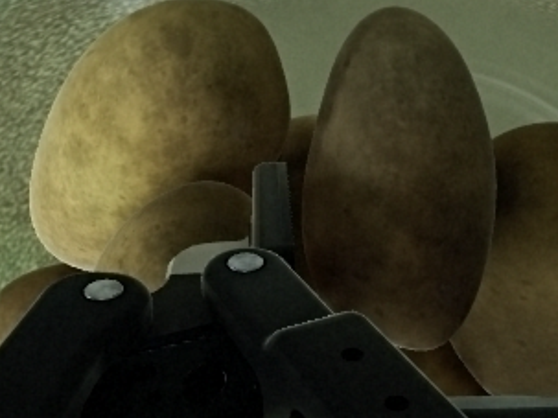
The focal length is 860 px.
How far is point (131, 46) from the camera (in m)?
0.193
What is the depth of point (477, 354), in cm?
25.5
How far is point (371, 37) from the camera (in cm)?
20.6
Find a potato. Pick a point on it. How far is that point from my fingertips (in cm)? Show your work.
Where the fingertips would meet: at (435, 198), depth ≈ 17.1 cm
Potato: at (371, 218), depth ≈ 19.7 cm
Ahead = object depth − fingertip depth = 19.7 − 17.1 = 2.6 cm
Right of the fingertips ≈ -1.2 cm
Down from the fingertips ≈ 0.7 cm
Distance = √(ahead² + right² + down²) = √(2.6² + (-1.2)² + 0.7²) = 2.9 cm
